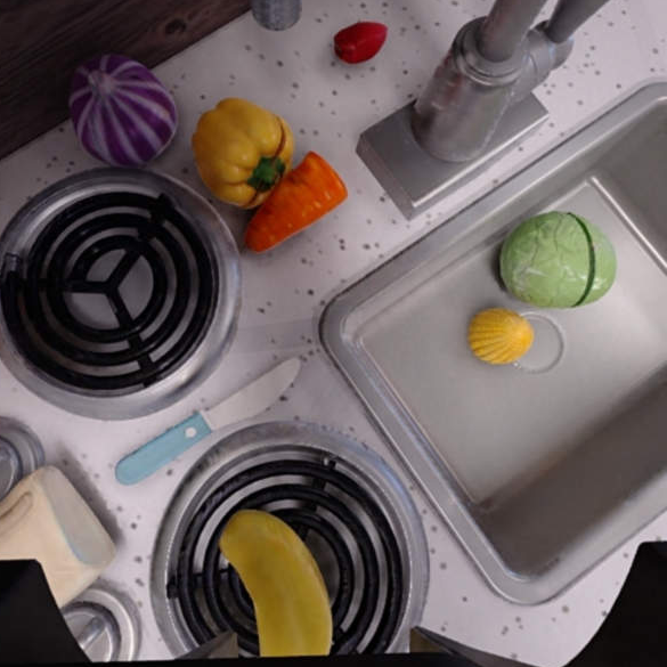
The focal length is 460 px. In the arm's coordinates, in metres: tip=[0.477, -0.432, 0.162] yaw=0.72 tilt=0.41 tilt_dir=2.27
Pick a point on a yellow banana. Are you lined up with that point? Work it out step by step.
Yellow banana: pixel (292, 570)
Spot straight below the gripper: (314, 538)
Gap right in the picture ≈ -0.011 m
Gap up in the picture ≈ 0.001 m
Picture right, in the arm's axes = (cos(yaw), sin(yaw)) = (cos(0.72), sin(0.72)) = (0.752, 0.659)
Picture up, in the arm's axes = (-sin(yaw), cos(yaw)) = (-0.659, 0.752)
Move = gap right * picture right + gap up * picture up = -0.011 * (0.752, 0.659) + 0.001 * (-0.659, 0.752) = (-0.009, -0.006) m
Target = tip + move = (0.477, -0.432) + (-0.009, -0.006) = (0.468, -0.438) m
Length of the move = sqrt((-0.009)^2 + (-0.006)^2) = 0.011 m
Lined up (within 0.02 m)? 0.011 < 0.02, so yes
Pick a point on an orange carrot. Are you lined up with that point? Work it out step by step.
Orange carrot: pixel (262, 233)
Spot straight below the gripper: (314, 538)
Gap right in the picture ≈ -0.021 m
Gap up in the picture ≈ 0.152 m
Picture right, in the arm's axes = (cos(yaw), sin(yaw)) = (cos(0.72), sin(0.72)) = (0.752, 0.659)
Picture up, in the arm's axes = (-sin(yaw), cos(yaw)) = (-0.659, 0.752)
Move = gap right * picture right + gap up * picture up = -0.021 * (0.752, 0.659) + 0.152 * (-0.659, 0.752) = (-0.116, 0.100) m
Target = tip + move = (0.477, -0.432) + (-0.116, 0.100) = (0.361, -0.332) m
Length of the move = sqrt((-0.116)^2 + 0.100^2) = 0.153 m
Lined up (within 0.02 m)? 0.153 >= 0.02, so no
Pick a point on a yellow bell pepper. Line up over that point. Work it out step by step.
Yellow bell pepper: pixel (244, 141)
Spot straight below the gripper: (314, 538)
Gap right in the picture ≈ -0.026 m
Gap up in the picture ≈ 0.185 m
Picture right, in the arm's axes = (cos(yaw), sin(yaw)) = (cos(0.72), sin(0.72)) = (0.752, 0.659)
Picture up, in the arm's axes = (-sin(yaw), cos(yaw)) = (-0.659, 0.752)
Move = gap right * picture right + gap up * picture up = -0.026 * (0.752, 0.659) + 0.185 * (-0.659, 0.752) = (-0.141, 0.122) m
Target = tip + move = (0.477, -0.432) + (-0.141, 0.122) = (0.336, -0.310) m
Length of the move = sqrt((-0.141)^2 + 0.122^2) = 0.186 m
Lined up before moving (within 0.02 m)? 0.186 >= 0.02, so no
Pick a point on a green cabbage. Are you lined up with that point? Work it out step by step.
Green cabbage: pixel (559, 270)
Spot straight below the gripper: (314, 538)
Gap right in the picture ≈ 0.146 m
Gap up in the picture ≈ 0.135 m
Picture right, in the arm's axes = (cos(yaw), sin(yaw)) = (cos(0.72), sin(0.72)) = (0.752, 0.659)
Picture up, in the arm's axes = (-sin(yaw), cos(yaw)) = (-0.659, 0.752)
Move = gap right * picture right + gap up * picture up = 0.146 * (0.752, 0.659) + 0.135 * (-0.659, 0.752) = (0.021, 0.198) m
Target = tip + move = (0.477, -0.432) + (0.021, 0.198) = (0.498, -0.234) m
Length of the move = sqrt(0.021^2 + 0.198^2) = 0.199 m
Lined up (within 0.02 m)? 0.199 >= 0.02, so no
